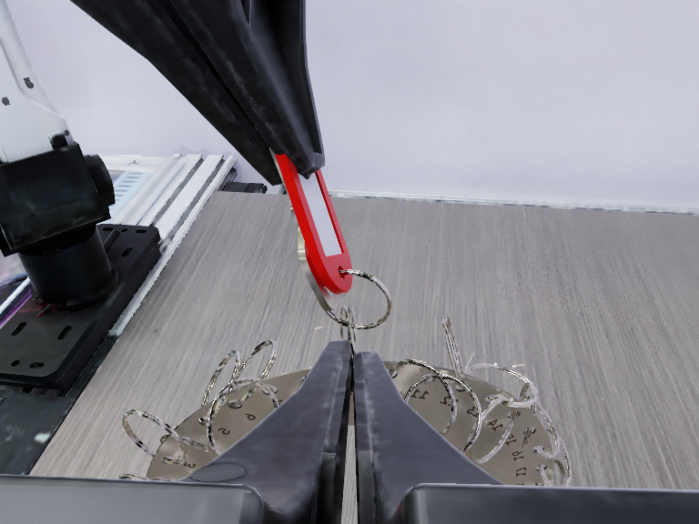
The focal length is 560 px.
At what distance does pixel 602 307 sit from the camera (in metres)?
0.493

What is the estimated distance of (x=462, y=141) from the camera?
2.278 ft

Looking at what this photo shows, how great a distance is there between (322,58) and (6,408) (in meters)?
0.478

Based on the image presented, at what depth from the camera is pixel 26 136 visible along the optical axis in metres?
0.374

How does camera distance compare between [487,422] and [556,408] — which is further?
[556,408]

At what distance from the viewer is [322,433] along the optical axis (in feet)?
0.282

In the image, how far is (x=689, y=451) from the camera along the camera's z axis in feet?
1.234

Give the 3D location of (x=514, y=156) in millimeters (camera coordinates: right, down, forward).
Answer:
(206, -131, 697)

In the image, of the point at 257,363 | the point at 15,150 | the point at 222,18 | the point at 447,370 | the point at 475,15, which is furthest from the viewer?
the point at 475,15

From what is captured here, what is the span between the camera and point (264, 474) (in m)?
0.069

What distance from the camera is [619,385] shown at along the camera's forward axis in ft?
1.386

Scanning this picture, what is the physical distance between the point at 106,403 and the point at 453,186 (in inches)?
19.38

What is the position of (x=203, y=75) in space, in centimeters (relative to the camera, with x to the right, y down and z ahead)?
(-3.0, -3.8, 11.3)

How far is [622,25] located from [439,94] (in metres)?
0.202

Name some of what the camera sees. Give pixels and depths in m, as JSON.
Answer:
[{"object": "silver keyring", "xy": [468, 430], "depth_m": 0.175}]

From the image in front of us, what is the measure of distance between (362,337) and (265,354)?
0.082 metres

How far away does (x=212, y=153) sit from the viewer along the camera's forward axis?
0.754m

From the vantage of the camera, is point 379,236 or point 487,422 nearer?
point 487,422
